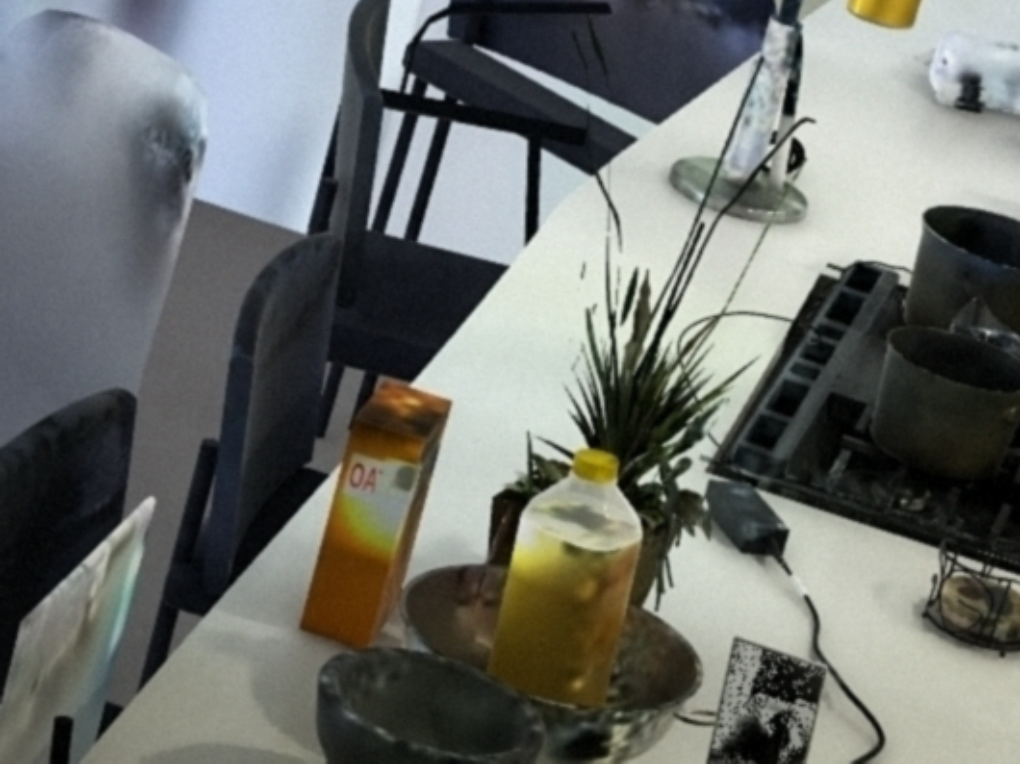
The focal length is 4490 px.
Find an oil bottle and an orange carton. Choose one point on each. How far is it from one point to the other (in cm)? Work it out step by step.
Oil bottle: at (551, 639), depth ≈ 393.9 cm
Orange carton: at (387, 430), depth ≈ 400.4 cm
Difference across the image ≈ 23.5 cm
Depth difference = 400.4 - 393.9 = 6.5 cm
Distance = √(difference across the image² + depth difference²) = √(23.5² + 6.5²) = 24.4 cm
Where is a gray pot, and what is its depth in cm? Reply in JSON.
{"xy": [967, 399], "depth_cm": 475.8}
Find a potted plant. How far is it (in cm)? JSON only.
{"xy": [639, 405], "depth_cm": 403.8}
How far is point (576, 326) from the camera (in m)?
5.03
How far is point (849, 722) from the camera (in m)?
4.21
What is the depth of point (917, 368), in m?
4.76
